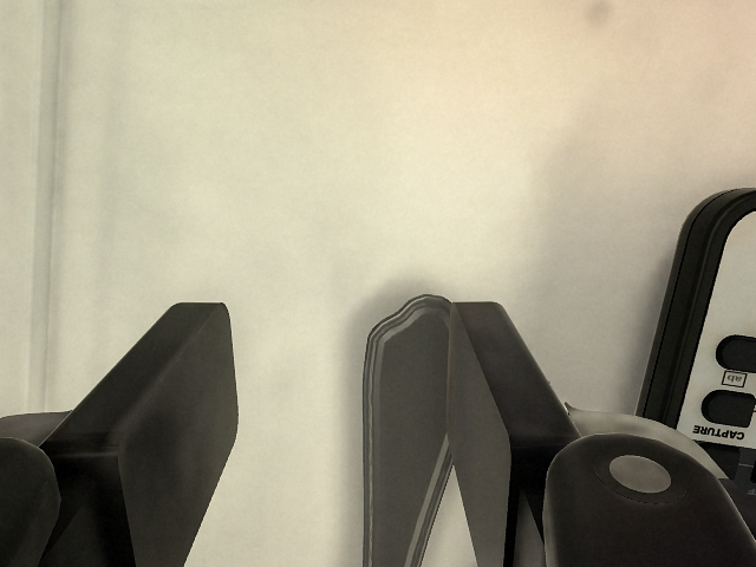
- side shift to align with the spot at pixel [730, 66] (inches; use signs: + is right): 2.7
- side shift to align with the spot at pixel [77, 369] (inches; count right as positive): -2.1
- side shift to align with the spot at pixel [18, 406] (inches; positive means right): -2.5
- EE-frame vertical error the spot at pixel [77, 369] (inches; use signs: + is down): 0.6
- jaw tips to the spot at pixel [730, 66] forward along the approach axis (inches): 1.3
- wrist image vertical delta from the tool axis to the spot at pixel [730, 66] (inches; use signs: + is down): -1.6
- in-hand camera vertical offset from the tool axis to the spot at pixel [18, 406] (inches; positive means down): 0.8
